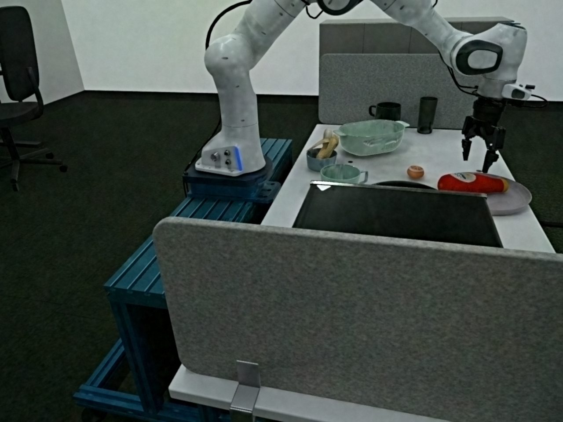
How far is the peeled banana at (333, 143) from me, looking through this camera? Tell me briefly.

1473 mm or so.

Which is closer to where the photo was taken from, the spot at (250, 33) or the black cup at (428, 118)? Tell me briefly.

The spot at (250, 33), it seems.

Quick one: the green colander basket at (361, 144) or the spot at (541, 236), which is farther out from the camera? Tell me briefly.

The green colander basket at (361, 144) sits farther back.

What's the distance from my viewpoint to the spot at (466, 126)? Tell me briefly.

1234 mm.

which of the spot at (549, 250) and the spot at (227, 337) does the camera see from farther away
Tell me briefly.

I'd go with the spot at (549, 250).

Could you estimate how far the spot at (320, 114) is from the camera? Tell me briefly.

It's about 1973 mm away.

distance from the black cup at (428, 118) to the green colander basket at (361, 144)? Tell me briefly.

About 431 mm apart.

